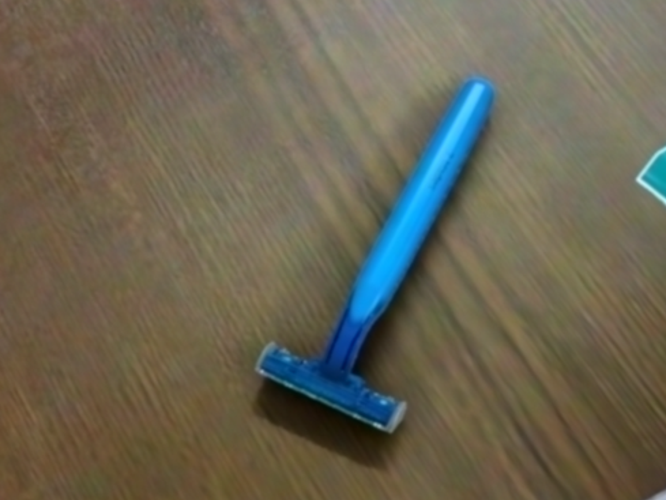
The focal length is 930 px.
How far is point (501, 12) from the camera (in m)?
0.31
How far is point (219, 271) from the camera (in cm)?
28.6
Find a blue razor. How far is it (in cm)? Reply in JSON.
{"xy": [459, 121], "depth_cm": 28.4}
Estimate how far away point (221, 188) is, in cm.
29.5
